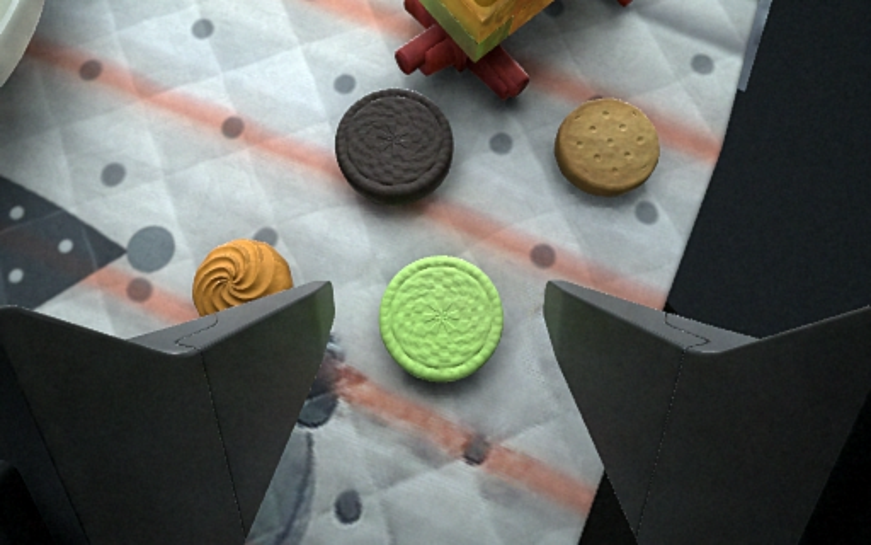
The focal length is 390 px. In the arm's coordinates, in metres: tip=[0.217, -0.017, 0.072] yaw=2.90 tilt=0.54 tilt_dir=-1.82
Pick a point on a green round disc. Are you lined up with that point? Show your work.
Green round disc: pixel (451, 341)
Going straight down, the gripper lands at: (438, 307)
Gap right in the picture ≈ 0.004 m
Gap up in the picture ≈ -0.010 m
Picture right, in the arm's axes = (cos(yaw), sin(yaw)) = (cos(2.90), sin(2.90)) = (-0.971, 0.239)
Picture up, in the arm's axes = (-sin(yaw), cos(yaw)) = (-0.239, -0.971)
Move = gap right × picture right + gap up × picture up = 0.004 × (-0.971, 0.239) + (-0.010) × (-0.239, -0.971) = (-0.001, 0.011) m
New position = tip + move = (0.217, -0.017) + (-0.001, 0.011) = (0.216, -0.006) m
Distance to move = √((-0.001)² + 0.011²) = 0.011 m
Lined up (within 0.02 m)? 0.011 < 0.02, so yes
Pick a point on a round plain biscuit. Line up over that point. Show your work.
Round plain biscuit: pixel (597, 155)
Going straight down, the gripper lands at: (438, 307)
Gap right in the picture ≈ 0.057 m
Gap up in the picture ≈ 0.055 m
Picture right, in the arm's axes = (cos(yaw), sin(yaw)) = (cos(2.90), sin(2.90)) = (-0.971, 0.239)
Picture up, in the arm's axes = (-sin(yaw), cos(yaw)) = (-0.239, -0.971)
Move = gap right × picture right + gap up × picture up = 0.057 × (-0.971, 0.239) + 0.055 × (-0.239, -0.971) = (-0.068, -0.040) m
New position = tip + move = (0.217, -0.017) + (-0.068, -0.040) = (0.149, -0.057) m
Distance to move = √((-0.068)² + (-0.040)²) = 0.079 m
Lined up to begin with (within 0.02 m)? 0.079 ≥ 0.02, so no
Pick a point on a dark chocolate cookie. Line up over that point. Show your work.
Dark chocolate cookie: pixel (407, 159)
Going straight down, the gripper lands at: (438, 307)
Gap right in the picture ≈ -0.011 m
Gap up in the picture ≈ 0.052 m
Picture right, in the arm's axes = (cos(yaw), sin(yaw)) = (cos(2.90), sin(2.90)) = (-0.971, 0.239)
Picture up, in the arm's axes = (-sin(yaw), cos(yaw)) = (-0.239, -0.971)
Move = gap right × picture right + gap up × picture up = -0.011 × (-0.971, 0.239) + 0.052 × (-0.239, -0.971) = (-0.002, -0.053) m
New position = tip + move = (0.217, -0.017) + (-0.002, -0.053) = (0.215, -0.070) m
Distance to move = √((-0.002)² + (-0.053)²) = 0.053 m
Lined up to begin with (within 0.02 m)? 0.053 ≥ 0.02, so no
